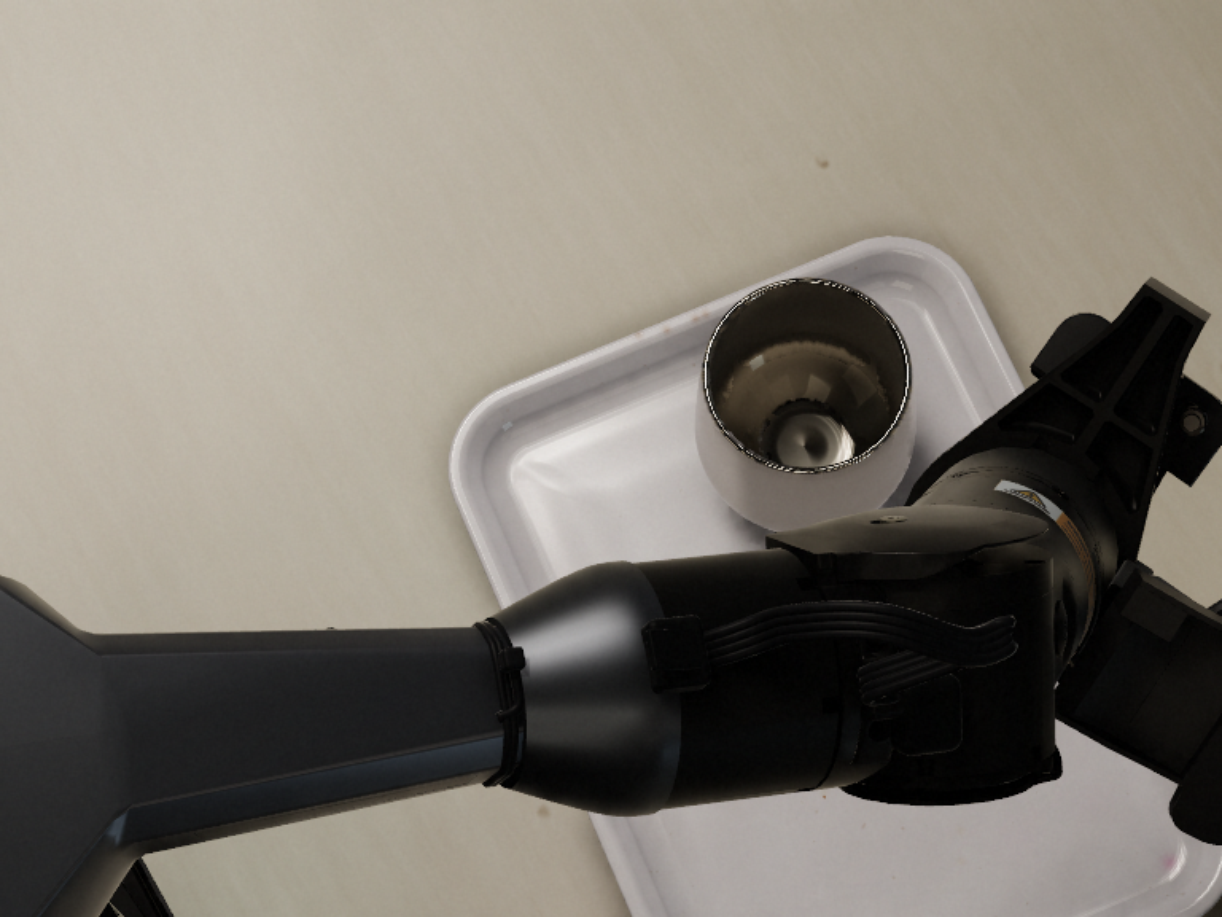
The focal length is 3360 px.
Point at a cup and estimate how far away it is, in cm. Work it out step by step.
Pixel: (777, 432)
Endpoints: (695, 404), (916, 404)
Span in the image = 916 - 695 = 221 px
Real span ≈ 7.2 cm
Distance from the camera = focal length × real span / span in the image = 3360 × 7.2 / 221 = 109.5 cm
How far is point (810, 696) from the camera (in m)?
0.76
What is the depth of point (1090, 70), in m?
1.21
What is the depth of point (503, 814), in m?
1.13
